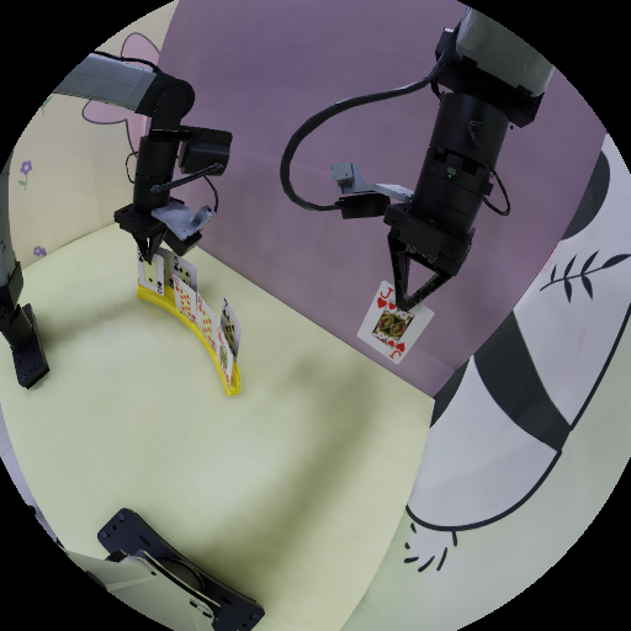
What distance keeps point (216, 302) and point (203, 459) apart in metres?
0.298

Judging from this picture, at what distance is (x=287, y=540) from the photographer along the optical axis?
0.201 m

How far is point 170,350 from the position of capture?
0.342 meters

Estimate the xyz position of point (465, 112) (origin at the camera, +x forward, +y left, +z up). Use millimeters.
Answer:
(96, -101, 137)

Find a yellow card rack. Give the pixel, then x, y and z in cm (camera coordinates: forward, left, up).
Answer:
(142,291), at (38.1, 34.1, 4.7)

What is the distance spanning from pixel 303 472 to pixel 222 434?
0.123 m

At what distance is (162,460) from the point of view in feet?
0.735

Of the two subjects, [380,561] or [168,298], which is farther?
[168,298]

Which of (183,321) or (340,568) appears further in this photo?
(183,321)

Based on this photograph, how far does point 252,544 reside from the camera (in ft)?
0.608

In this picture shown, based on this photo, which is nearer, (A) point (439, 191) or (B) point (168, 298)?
(A) point (439, 191)

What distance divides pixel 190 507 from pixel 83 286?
49.8 cm

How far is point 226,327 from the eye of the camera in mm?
321

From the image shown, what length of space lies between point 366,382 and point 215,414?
10.55 inches

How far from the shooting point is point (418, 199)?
15.8cm

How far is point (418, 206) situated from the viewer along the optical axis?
6.29 inches

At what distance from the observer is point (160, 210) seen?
25.3 cm

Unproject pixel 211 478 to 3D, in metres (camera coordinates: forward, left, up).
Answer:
(0.233, 0.132, -0.208)
